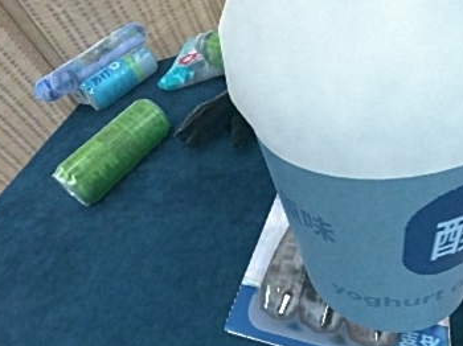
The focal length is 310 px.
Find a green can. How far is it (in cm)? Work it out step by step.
Position in the image: (114, 143)
Edges: (68, 191), (161, 110)
Apparent size = √((161 - 68)² + (191 - 110)²) = 123 px
True size ≈ 14.3 cm
Distance from the camera = focal length × true size / apparent size = 310 × 14.3 / 123 = 36.0 cm
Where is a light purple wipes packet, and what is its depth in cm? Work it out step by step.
Position in the image: (60, 83)
Edges: (35, 98), (145, 27)
Apparent size = √((145 - 35)² + (98 - 27)²) = 131 px
True size ≈ 23.2 cm
Distance from the camera = focal length × true size / apparent size = 310 × 23.2 / 131 = 54.9 cm
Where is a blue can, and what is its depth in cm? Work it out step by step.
Position in the image: (98, 89)
Edges: (86, 100), (151, 53)
Apparent size = √((151 - 86)² + (100 - 53)²) = 80 px
True size ≈ 14.8 cm
Distance from the camera = focal length × true size / apparent size = 310 × 14.8 / 80 = 57.4 cm
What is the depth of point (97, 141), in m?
0.357
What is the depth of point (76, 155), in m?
0.348
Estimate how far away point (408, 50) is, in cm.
3.8
